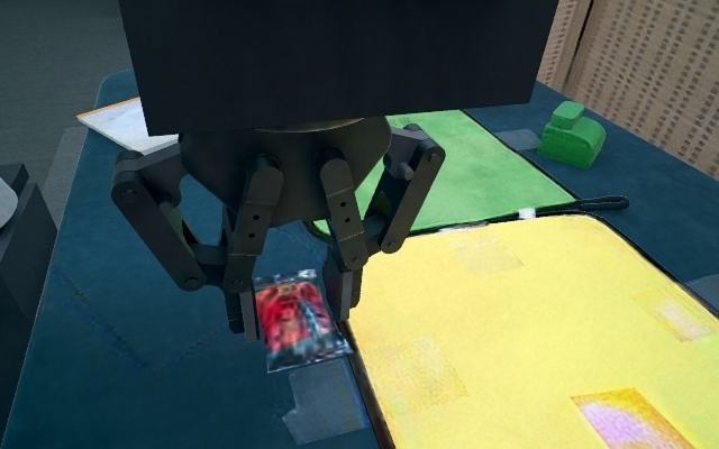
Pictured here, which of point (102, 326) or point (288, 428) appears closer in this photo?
point (288, 428)

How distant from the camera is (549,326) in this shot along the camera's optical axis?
34.9 cm

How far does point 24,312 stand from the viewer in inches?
16.44

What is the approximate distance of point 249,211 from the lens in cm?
17.9

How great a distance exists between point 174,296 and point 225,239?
0.179 meters

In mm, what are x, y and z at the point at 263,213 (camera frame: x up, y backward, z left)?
(4, -182, 38)

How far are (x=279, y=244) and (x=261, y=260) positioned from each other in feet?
0.088

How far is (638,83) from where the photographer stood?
962 mm

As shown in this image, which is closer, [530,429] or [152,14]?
[152,14]

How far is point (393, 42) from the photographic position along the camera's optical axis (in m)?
0.096

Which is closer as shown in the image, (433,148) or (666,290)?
(433,148)

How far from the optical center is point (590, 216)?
1.540 ft

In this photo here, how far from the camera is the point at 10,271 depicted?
405 mm

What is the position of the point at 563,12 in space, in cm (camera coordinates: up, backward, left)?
(47.3, -103.1, -45.5)

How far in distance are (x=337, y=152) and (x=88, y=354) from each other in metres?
0.252

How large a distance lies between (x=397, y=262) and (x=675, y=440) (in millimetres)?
223

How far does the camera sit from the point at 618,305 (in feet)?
1.212
